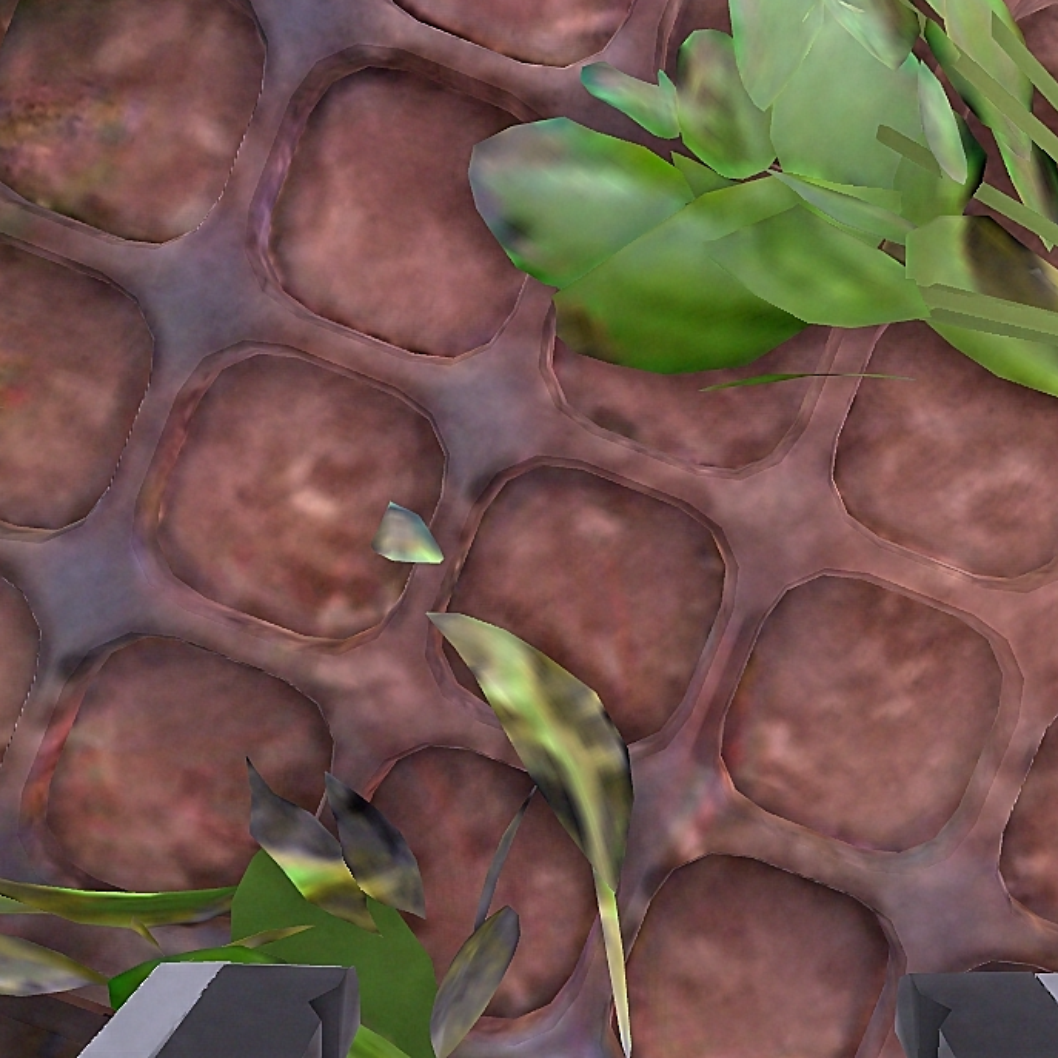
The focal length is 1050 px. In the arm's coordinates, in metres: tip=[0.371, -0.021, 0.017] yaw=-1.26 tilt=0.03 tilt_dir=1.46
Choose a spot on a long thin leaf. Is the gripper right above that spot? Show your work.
Long thin leaf: pixel (575, 746)
Where the gripper would land: (635, 797)
Offset right in the picture ≈ -0.008 m
Offset up in the picture ≈ 0.008 m
Picture right, in the arm's axes = (cos(yaw), sin(yaw)) = (cos(-1.26), sin(-1.26)) = (0.306, -0.952)
Picture up, in the arm's axes = (-sin(yaw), cos(yaw)) = (0.952, 0.306)
Move = offset right · picture right + offset up · picture up = -0.008 · (0.306, -0.952) + 0.008 · (0.952, 0.306) = (0.005, 0.010) m
Target = tip + move = (0.371, -0.021) + (0.005, 0.010) = (0.376, -0.011) m
Length of the move = √(0.005² + 0.010²) = 0.011 m
Lined up (within 0.02 m)? 0.011 < 0.02, so yes
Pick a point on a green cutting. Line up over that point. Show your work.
Green cutting: pixel (726, 259)
Where the gripper would land: (635, 797)
Offset right in the picture ≈ 0.010 m
Offset up in the picture ≈ 0.071 m
Picture right, in the arm's axes = (cos(yaw), sin(yaw)) = (cos(-1.26), sin(-1.26)) = (0.306, -0.952)
Picture up, in the arm's axes = (-sin(yaw), cos(yaw)) = (0.952, 0.306)
Move = offset right · picture right + offset up · picture up = 0.010 · (0.306, -0.952) + 0.071 · (0.952, 0.306) = (0.071, 0.012) m
Target = tip + move = (0.371, -0.021) + (0.071, 0.012) = (0.442, -0.009) m
Length of the move = √(0.071² + 0.012²) = 0.072 m
Lined up to begin with (within 0.02 m)? 0.072 ≥ 0.02, so no
